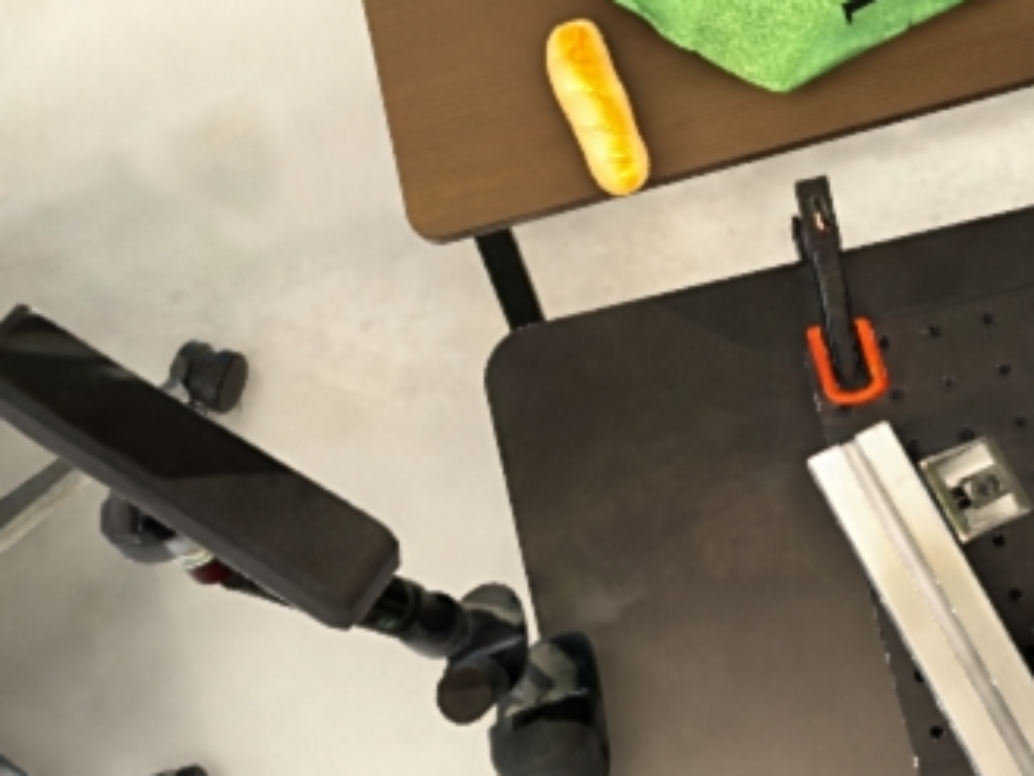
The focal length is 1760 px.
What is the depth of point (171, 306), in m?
1.725
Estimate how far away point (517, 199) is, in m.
0.933
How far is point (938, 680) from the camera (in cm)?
75.8
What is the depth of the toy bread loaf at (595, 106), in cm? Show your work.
Physical size ≈ 9.9 cm
Edge pixels: (562, 25), (630, 191)
Size in pixels = √((630 - 562)² + (191 - 25)²) = 179 px
Distance from the camera = focal length · physical size / size in pixels = 1760 · 9.9 / 179 = 97.3 cm
